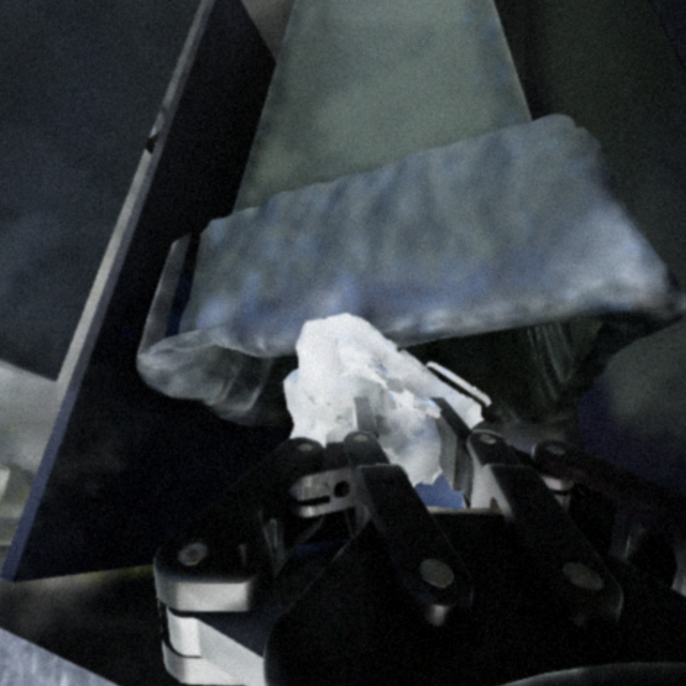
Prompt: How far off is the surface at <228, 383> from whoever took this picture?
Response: 39.4 cm

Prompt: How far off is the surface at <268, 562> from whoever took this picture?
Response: 7.3 cm

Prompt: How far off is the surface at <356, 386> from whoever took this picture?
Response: 18.0 cm

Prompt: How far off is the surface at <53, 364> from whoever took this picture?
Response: 27.6 cm

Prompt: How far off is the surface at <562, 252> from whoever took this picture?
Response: 19.8 cm

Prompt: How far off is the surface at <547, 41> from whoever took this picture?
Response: 48.3 cm

